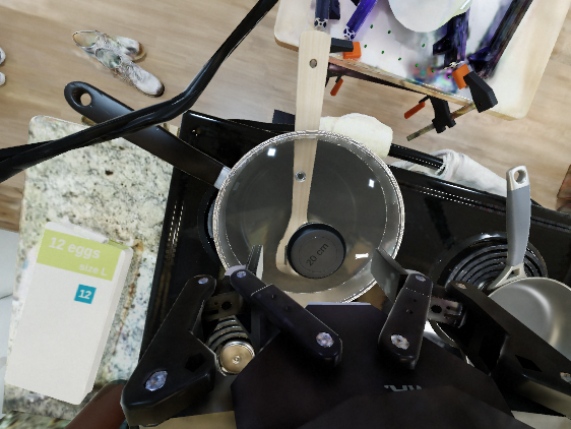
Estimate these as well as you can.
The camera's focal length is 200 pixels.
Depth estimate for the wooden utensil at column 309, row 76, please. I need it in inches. 7.2 inches
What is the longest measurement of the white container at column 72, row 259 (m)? 0.298 meters
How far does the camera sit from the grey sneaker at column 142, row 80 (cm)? 106.0 centimeters
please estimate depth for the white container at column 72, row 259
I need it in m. 0.322 meters
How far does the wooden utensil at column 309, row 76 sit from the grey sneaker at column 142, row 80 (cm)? 133.9 centimeters
